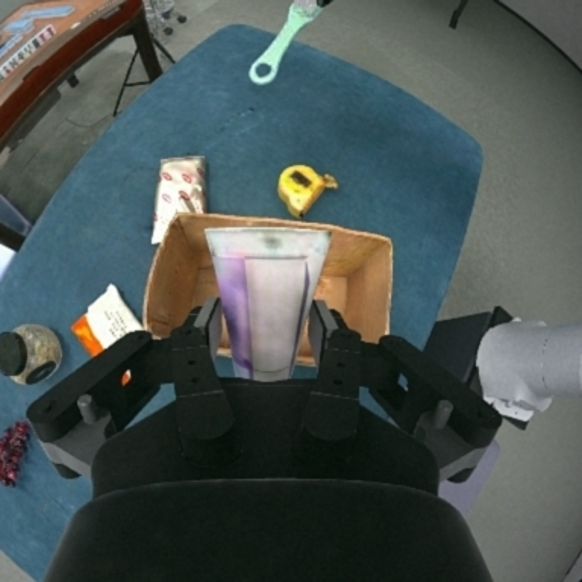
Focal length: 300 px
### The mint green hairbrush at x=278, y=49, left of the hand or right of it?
right

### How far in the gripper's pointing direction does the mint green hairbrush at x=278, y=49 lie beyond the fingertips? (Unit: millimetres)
around 180 mm

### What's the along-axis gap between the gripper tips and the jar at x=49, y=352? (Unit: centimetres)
around 17.5 cm

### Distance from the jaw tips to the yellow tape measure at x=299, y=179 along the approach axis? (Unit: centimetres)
around 32.8 cm

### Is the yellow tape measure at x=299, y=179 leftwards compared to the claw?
no

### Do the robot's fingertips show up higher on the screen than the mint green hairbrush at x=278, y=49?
no

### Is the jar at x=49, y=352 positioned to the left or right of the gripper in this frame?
left

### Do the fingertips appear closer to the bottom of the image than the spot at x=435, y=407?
no

